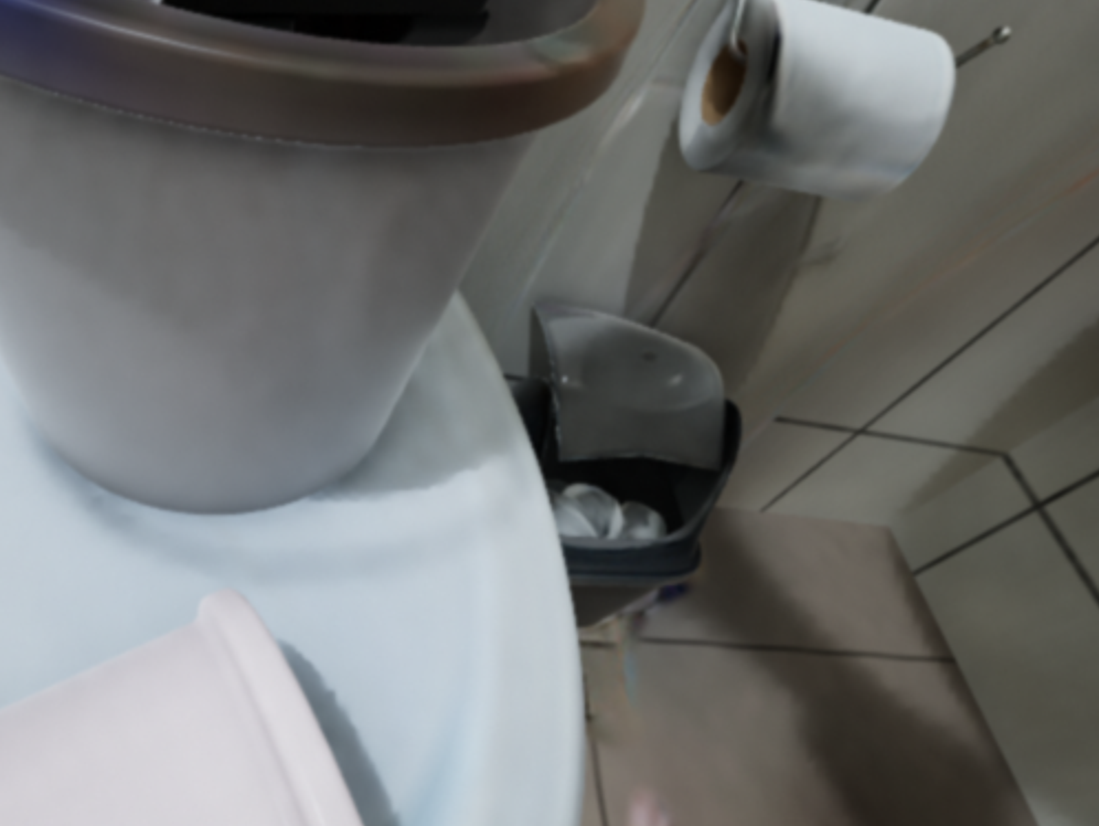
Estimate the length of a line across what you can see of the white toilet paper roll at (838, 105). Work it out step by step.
True size ~ 13.4 cm
Endpoints: (690, 69), (939, 131)
Apparent size = sqrt((939 - 690)**2 + (131 - 69)**2) = 257 px
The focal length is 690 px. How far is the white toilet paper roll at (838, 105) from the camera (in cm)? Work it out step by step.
Depth = focal length * true size / apparent size = 690 * 13.4 / 257 = 36.0 cm
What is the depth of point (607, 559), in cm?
56.8
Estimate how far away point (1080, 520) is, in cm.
72.9
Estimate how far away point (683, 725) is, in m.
0.688
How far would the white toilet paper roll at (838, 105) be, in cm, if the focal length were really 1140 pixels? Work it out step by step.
Depth = focal length * true size / apparent size = 1140 * 13.4 / 257 = 59.4 cm
